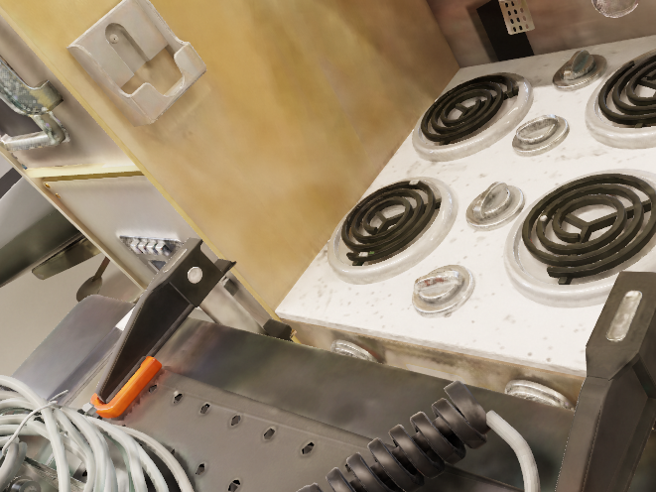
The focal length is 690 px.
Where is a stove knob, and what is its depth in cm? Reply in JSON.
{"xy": [445, 278], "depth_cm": 53.2}
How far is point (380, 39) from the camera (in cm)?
72.8
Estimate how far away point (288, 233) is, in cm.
65.9
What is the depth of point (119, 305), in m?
0.481
